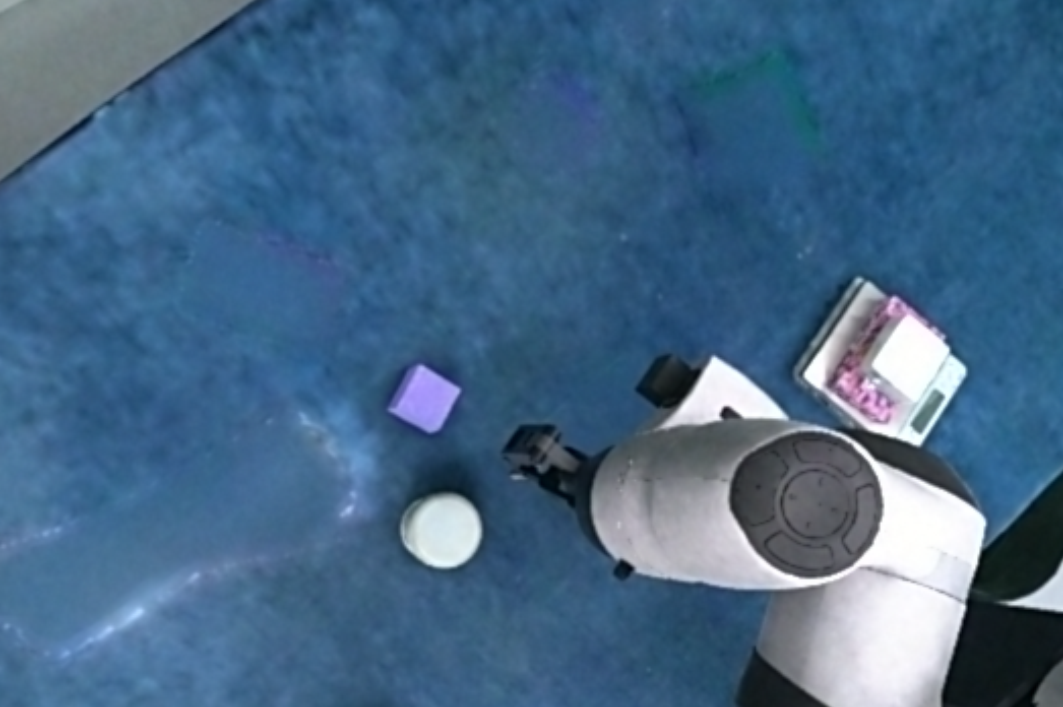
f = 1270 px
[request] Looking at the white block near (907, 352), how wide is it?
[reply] roughly 5.2 cm
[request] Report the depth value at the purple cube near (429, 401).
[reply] roughly 94.3 cm
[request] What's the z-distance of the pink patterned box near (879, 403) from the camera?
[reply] roughly 103.2 cm
